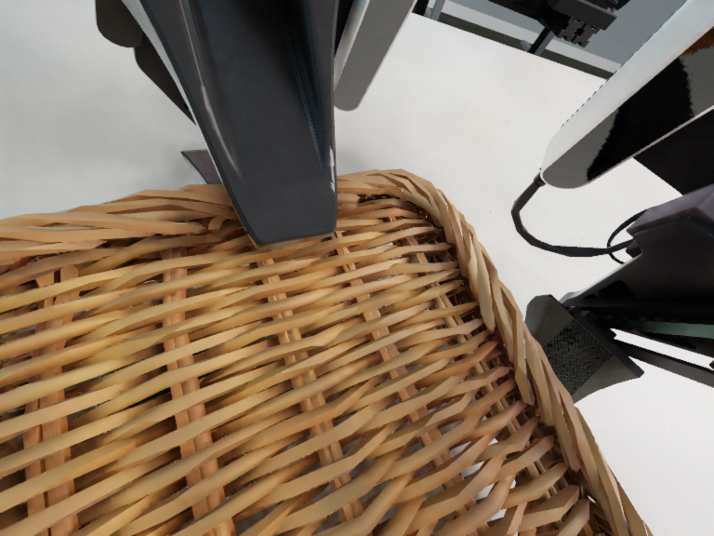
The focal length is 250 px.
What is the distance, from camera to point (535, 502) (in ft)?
0.221

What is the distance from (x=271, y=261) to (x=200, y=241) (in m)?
0.019

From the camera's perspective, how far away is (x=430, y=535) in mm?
57

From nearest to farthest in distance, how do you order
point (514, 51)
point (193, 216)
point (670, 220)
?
point (193, 216) → point (670, 220) → point (514, 51)

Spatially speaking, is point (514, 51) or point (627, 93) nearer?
point (627, 93)

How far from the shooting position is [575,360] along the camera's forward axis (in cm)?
13.2

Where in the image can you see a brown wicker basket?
(546,436)

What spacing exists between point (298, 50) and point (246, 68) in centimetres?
1.4

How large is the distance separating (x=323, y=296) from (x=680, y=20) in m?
0.122

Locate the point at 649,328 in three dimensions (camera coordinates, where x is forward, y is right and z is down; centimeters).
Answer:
(11.3, 13.0, 2.7)

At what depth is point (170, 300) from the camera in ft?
0.204

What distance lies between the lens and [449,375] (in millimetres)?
71

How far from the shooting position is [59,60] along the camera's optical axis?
0.179 metres

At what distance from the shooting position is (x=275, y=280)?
0.069 m

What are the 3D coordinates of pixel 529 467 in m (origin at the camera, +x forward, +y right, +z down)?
(0.067, 0.046, 0.053)

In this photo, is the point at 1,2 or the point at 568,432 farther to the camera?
the point at 1,2

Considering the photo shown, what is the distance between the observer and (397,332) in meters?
0.070

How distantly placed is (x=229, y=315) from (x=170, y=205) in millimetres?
31
